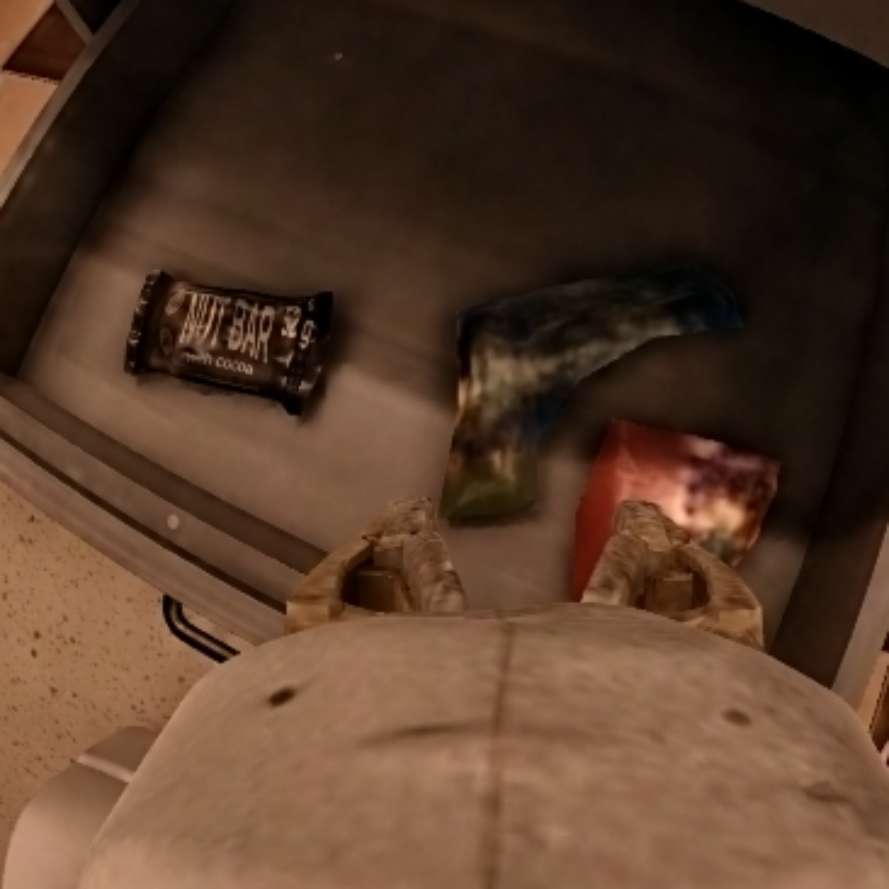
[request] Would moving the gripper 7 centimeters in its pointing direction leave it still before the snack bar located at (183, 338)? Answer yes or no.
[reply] Yes
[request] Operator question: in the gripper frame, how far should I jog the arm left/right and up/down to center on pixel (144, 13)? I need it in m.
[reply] left by 0.249 and up by 0.262
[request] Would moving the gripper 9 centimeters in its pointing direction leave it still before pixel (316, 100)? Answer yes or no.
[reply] Yes
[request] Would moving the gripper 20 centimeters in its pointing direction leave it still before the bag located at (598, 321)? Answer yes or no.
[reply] No
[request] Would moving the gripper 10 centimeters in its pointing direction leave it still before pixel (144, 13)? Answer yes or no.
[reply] Yes
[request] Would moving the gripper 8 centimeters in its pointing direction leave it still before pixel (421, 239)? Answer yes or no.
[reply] Yes
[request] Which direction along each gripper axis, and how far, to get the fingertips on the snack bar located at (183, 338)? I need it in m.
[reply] left by 0.196, up by 0.048 and forward by 0.144
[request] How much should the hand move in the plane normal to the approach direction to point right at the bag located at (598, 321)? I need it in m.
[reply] right by 0.036 and up by 0.055
